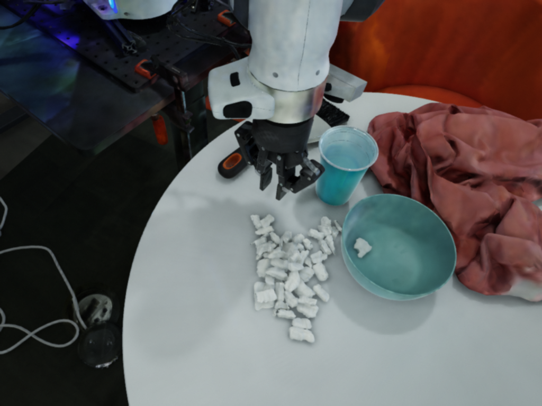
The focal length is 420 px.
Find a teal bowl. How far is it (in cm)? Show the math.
Position in the image: (397, 260)
Edges: (341, 247), (455, 247)
Apparent size = 455 - 341 = 114 px
Actual size: about 17.5 cm
Depth = focal length * actual size / apparent size = 420 * 17.5 / 114 = 64.5 cm
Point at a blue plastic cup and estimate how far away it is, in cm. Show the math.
Position in the image: (344, 149)
Edges: (316, 194), (361, 129)
Apparent size = sqrt((361 - 316)^2 + (194 - 129)^2) = 79 px
Actual size: about 13.4 cm
Depth = focal length * actual size / apparent size = 420 * 13.4 / 79 = 71.2 cm
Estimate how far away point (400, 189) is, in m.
0.72
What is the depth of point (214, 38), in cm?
56.3
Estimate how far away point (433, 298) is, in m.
0.64
